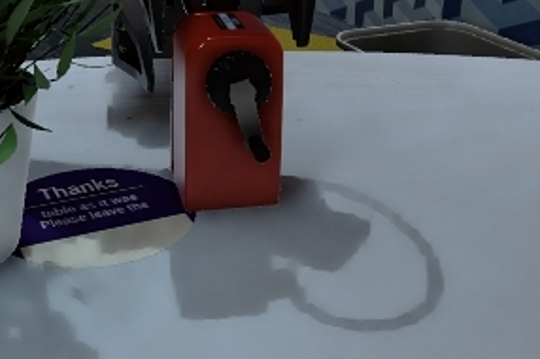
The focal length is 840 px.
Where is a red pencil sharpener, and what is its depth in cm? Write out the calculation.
Pixel: (216, 104)
Edges: (226, 11), (226, 209)
Span in the image = 209 - 11 = 198 px
Physical span ≈ 12.7 cm
Distance = focal length × physical span / span in the image = 840 × 12.7 / 198 = 53.9 cm
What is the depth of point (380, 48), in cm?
107.2
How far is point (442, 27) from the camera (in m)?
1.114
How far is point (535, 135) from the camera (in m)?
0.674
